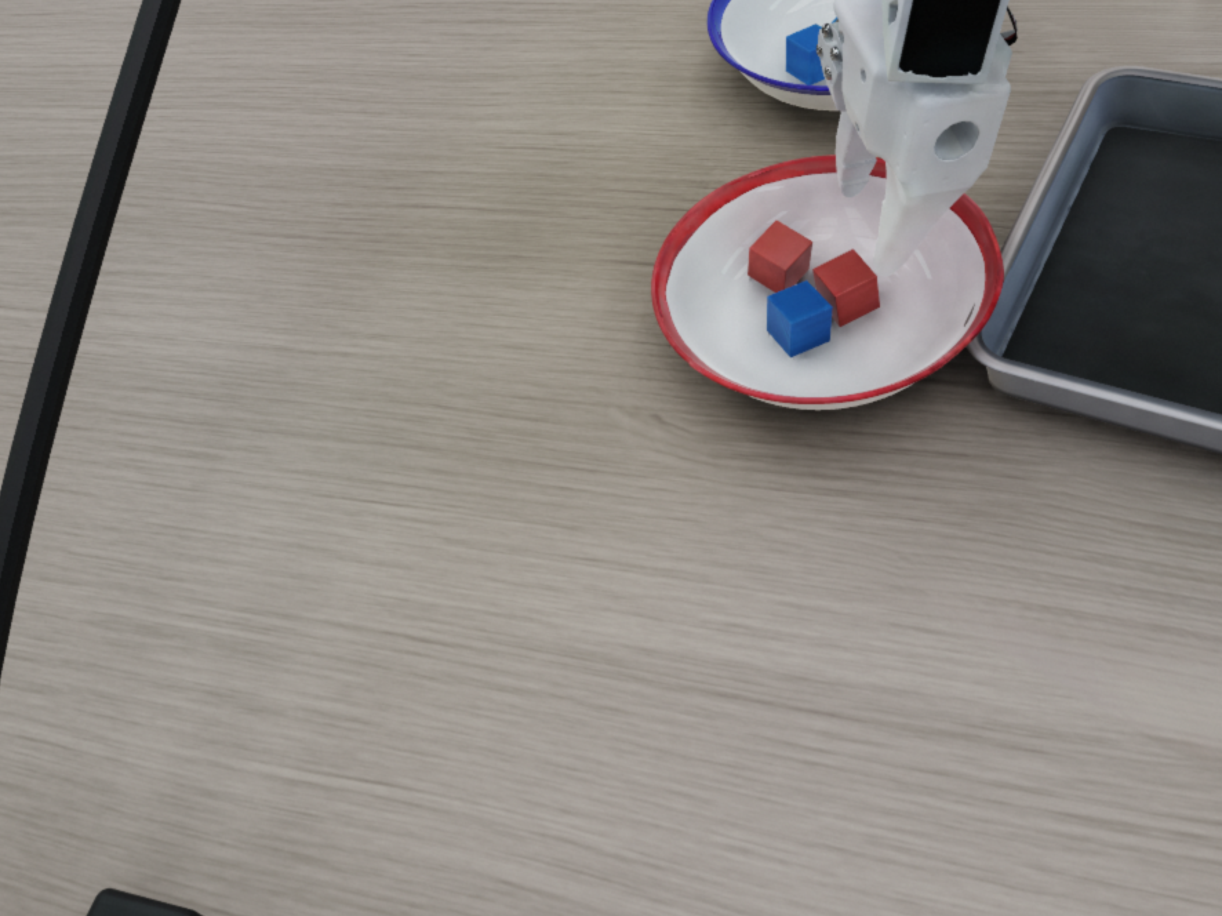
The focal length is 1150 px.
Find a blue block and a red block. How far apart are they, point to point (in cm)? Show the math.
Blue block: pixel (789, 316), depth ≈ 46.3 cm
Red block: pixel (850, 280), depth ≈ 47.0 cm
Offset across the image ≈ 3.0 cm
Depth offset = 47.0 - 46.3 = 0.7 cm
Total distance = √(offset across the image² + depth offset²) = √(3.0² + 0.7²) = 3.1 cm
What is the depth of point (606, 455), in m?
0.473
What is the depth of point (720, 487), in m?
0.453
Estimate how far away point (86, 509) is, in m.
0.506
